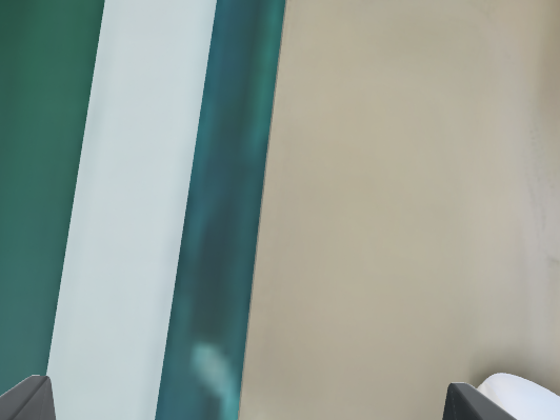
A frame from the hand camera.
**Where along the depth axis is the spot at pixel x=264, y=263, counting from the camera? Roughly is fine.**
0.26 metres

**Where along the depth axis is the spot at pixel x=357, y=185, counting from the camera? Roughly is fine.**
0.27 metres

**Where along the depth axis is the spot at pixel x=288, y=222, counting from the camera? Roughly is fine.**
0.26 metres

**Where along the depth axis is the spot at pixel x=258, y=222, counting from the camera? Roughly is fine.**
0.26 metres

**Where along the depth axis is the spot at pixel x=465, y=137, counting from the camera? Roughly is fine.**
0.28 metres

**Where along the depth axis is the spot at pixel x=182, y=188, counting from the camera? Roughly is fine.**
0.26 metres

